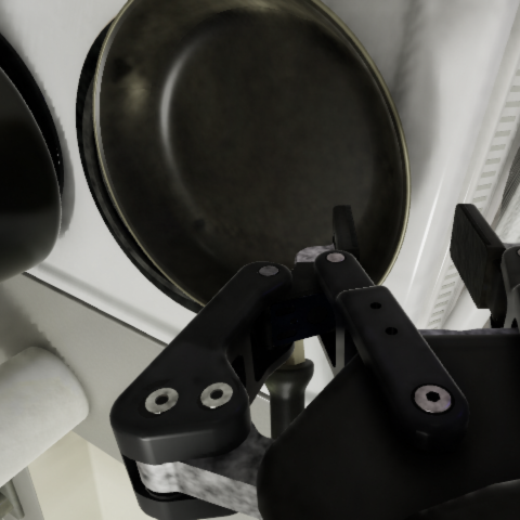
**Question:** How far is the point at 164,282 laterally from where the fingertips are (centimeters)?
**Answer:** 15.4 cm left.

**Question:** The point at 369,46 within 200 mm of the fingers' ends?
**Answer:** Yes.

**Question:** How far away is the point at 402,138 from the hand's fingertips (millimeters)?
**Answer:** 49 mm.

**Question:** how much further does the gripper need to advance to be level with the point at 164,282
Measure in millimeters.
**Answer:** 171 mm.

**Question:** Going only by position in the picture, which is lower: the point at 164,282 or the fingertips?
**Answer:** The point at 164,282.

